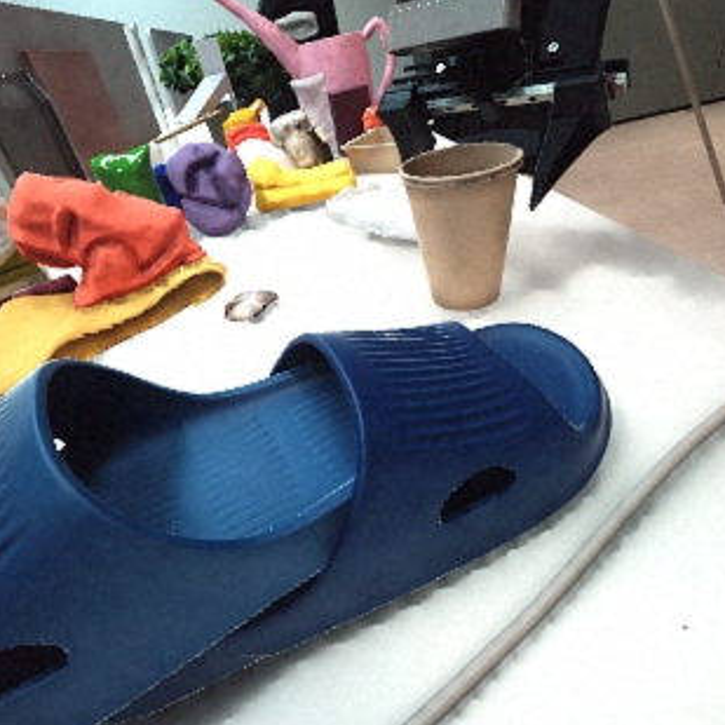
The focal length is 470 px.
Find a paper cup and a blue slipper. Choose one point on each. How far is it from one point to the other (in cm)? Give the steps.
Paper cup: pixel (465, 193), depth ≈ 29.1 cm
Blue slipper: pixel (463, 435), depth ≈ 17.9 cm
Difference across the image ≈ 13.2 cm
Depth difference = 29.1 − 17.9 = 11.2 cm
Straight-line distance = √(difference across the image² + depth difference²) = √(13.2² + 11.2²) = 17.3 cm
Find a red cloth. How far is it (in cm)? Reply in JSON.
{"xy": [118, 228], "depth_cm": 42.7}
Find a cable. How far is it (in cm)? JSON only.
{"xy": [538, 604], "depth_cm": 16.8}
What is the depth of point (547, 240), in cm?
42.1
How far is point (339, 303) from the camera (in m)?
0.399
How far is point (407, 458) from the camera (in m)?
0.165
